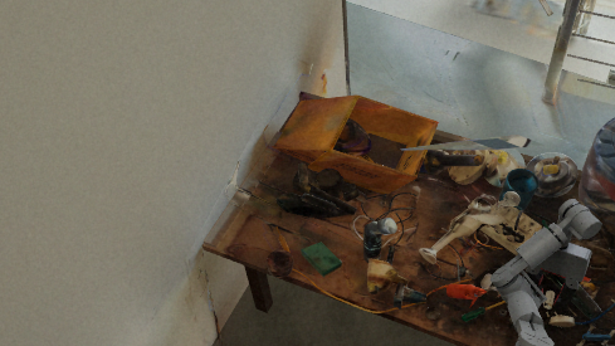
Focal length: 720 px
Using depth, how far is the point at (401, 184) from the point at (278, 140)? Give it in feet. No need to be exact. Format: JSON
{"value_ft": 2}
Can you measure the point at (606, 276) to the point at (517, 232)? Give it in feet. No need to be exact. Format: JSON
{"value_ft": 1}
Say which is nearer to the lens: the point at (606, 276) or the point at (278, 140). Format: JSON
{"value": "point at (606, 276)"}
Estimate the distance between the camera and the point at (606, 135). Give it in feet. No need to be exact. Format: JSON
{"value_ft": 8}
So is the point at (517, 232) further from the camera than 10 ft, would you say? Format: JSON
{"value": false}
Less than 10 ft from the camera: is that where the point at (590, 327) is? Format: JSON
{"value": true}
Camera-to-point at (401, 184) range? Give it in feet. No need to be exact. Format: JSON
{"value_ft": 9}
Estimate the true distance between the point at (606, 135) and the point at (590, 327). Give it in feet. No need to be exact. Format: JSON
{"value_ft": 2}
